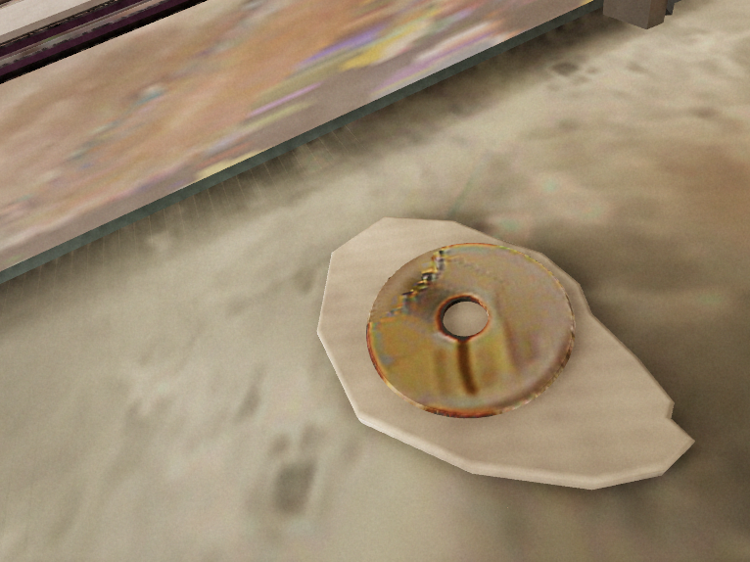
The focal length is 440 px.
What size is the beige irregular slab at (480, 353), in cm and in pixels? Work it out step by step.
Physical size ≈ 12.1 cm
Edges: (324, 296), (678, 425)
Apparent size = √((678 − 324)² + (425 − 296)²) = 377 px
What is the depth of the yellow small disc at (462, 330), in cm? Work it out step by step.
Physical size ≈ 7.0 cm
Edges: (366, 330), (575, 330)
Apparent size = 575 − 366 = 209 px
Distance = focal length × physical size ÷ apparent size = 440 × 7.0 ÷ 209 = 14.7 cm
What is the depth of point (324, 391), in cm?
15.7
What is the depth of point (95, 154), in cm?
18.9
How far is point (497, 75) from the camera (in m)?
0.27
